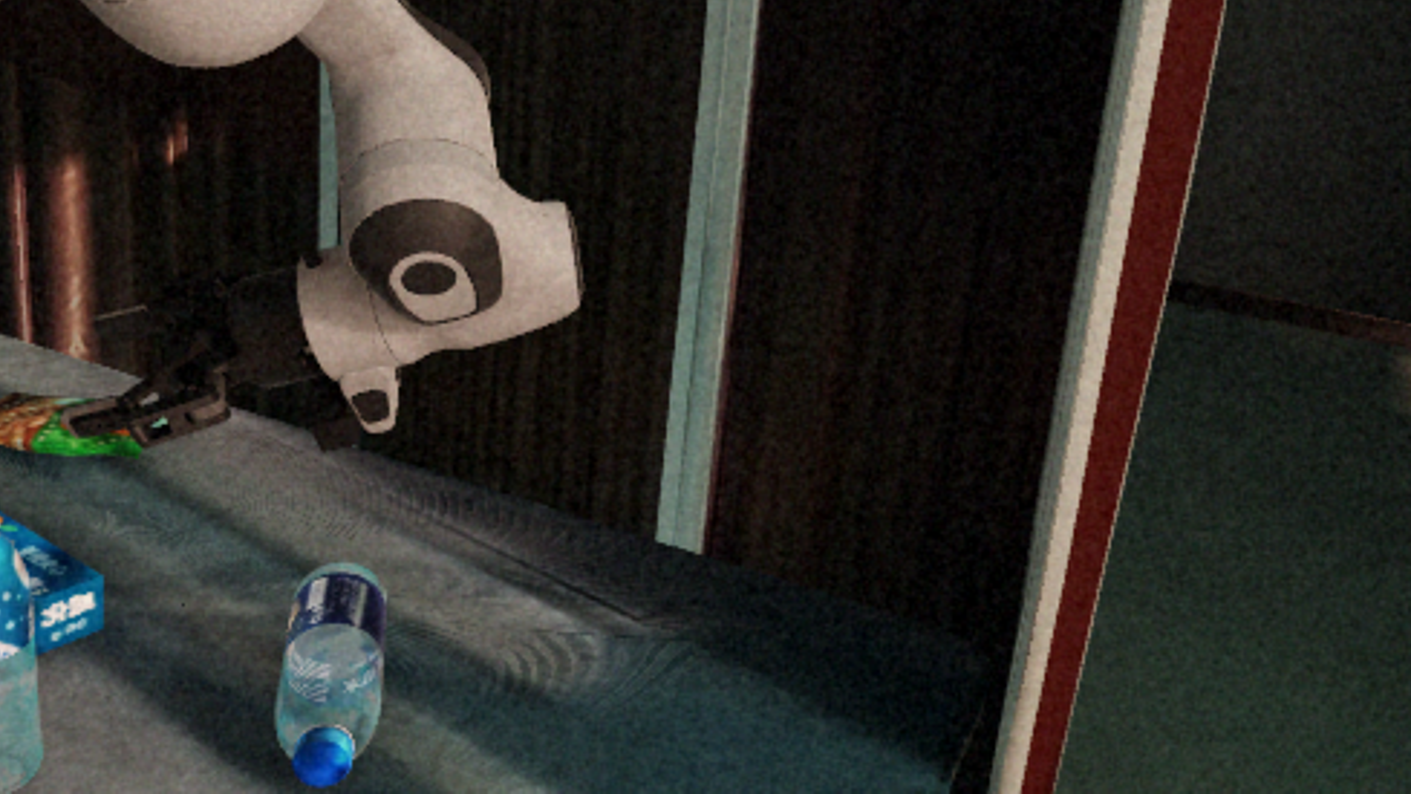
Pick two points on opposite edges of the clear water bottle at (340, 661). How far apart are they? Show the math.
Physical size ~ 6.7 cm
Opposite edges: (282, 656), (383, 665)
Size in pixels = sqrt((383 - 282)**2 + (665 - 656)**2) = 101 px
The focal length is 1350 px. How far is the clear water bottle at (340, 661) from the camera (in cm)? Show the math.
Distance from the camera = focal length * physical size / size in pixels = 1350 * 6.7 / 101 = 89.6 cm
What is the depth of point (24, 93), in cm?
171.4
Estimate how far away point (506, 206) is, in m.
0.83
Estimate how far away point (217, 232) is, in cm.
179.1
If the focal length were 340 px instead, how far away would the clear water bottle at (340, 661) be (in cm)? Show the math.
Distance from the camera = focal length * physical size / size in pixels = 340 * 6.7 / 101 = 22.6 cm
